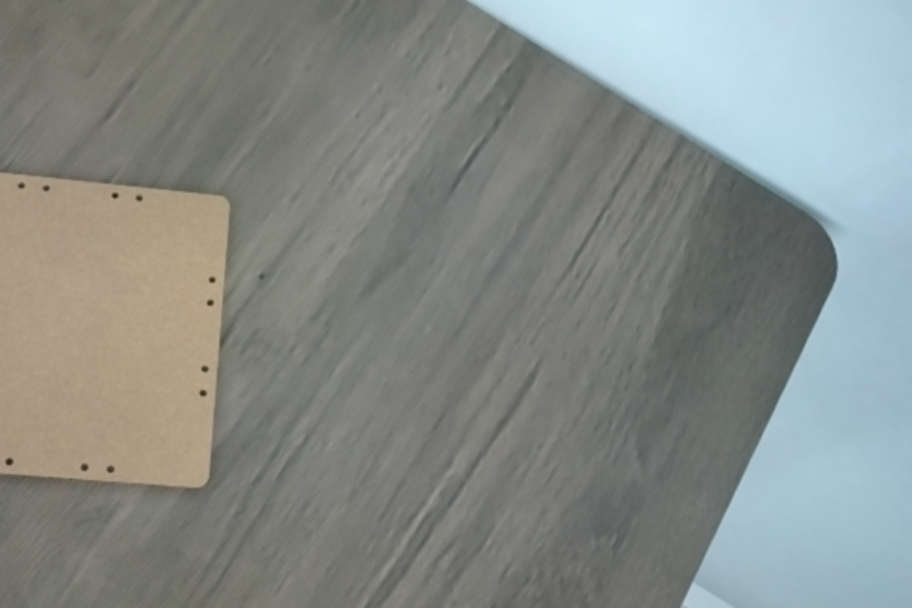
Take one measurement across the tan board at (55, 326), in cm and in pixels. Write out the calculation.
Real size ~ 14.8 cm
Endpoints: (43, 477), (67, 179)
Apparent size = sqrt((67 - 43)**2 + (477 - 179)**2) = 299 px
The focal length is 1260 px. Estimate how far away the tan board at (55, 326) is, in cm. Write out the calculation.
Distance = focal length * real size / apparent size = 1260 * 14.8 / 299 = 62.4 cm
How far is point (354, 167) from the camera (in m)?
0.658
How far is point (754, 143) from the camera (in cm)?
68.7
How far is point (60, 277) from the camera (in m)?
0.609
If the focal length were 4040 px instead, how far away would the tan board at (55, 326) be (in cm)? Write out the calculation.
Distance = focal length * real size / apparent size = 4040 * 14.8 / 299 = 200.0 cm
